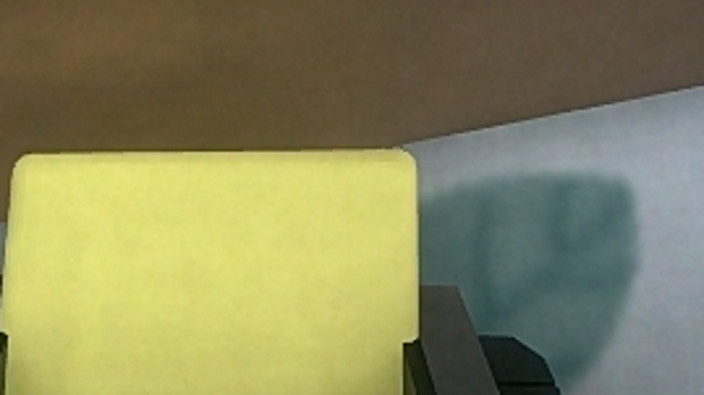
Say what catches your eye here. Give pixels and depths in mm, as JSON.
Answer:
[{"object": "yellow block", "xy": [132, 323], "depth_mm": 142}]

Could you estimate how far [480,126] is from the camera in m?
0.189

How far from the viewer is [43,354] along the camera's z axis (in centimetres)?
14.0

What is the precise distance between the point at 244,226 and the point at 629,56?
53 mm

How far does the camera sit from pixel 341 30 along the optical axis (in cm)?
15.1

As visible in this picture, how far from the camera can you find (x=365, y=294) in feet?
0.472

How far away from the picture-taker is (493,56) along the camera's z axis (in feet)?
0.550

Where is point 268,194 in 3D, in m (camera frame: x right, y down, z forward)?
(-0.007, 0.000, 0.145)

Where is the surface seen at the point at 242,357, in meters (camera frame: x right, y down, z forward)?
(-0.009, 0.013, 0.142)

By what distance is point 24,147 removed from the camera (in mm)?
161

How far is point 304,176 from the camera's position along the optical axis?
146mm

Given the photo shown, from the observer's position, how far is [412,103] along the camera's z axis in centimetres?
17.6
